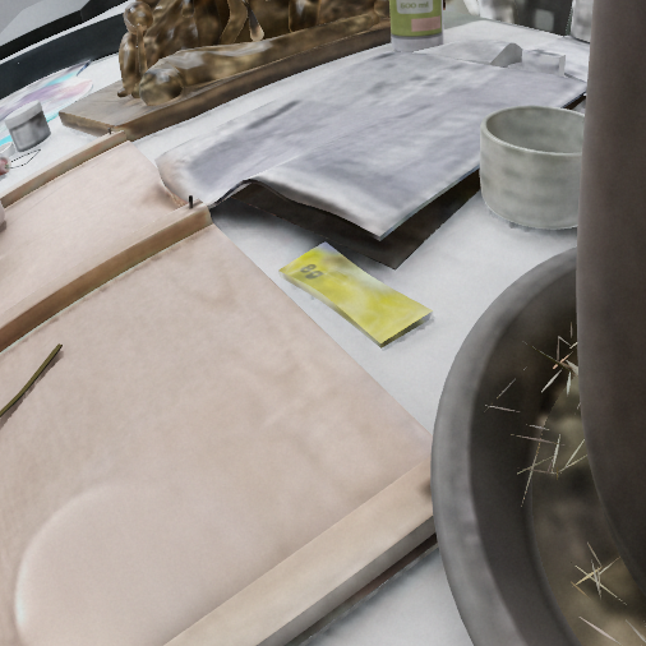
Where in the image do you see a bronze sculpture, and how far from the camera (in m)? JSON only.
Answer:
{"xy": [231, 12], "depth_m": 0.609}

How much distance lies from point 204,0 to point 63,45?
75.7 cm

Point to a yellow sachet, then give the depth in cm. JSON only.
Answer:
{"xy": [355, 292], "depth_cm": 28.7}

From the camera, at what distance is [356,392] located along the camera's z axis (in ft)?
0.79

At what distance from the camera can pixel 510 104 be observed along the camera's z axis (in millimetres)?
436

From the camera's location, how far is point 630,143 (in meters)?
0.08

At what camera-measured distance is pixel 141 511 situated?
0.708 ft

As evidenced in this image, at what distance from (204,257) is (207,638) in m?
0.24

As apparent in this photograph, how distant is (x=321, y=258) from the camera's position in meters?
0.32

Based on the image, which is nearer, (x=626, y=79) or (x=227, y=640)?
(x=626, y=79)

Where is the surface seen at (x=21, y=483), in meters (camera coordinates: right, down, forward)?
(-0.158, 0.071, 0.243)

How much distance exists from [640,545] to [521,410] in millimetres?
87

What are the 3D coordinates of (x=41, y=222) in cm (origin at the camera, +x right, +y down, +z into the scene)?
(-26.5, -10.1, 46.5)

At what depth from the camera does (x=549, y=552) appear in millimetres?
165

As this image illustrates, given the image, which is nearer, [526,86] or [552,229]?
[552,229]

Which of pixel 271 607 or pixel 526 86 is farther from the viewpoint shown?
pixel 526 86

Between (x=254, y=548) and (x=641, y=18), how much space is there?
19.8 centimetres

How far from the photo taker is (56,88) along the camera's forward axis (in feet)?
3.17

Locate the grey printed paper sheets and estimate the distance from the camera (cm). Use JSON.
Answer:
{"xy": [367, 146], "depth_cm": 37.8}

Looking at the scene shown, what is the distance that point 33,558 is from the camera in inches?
8.23
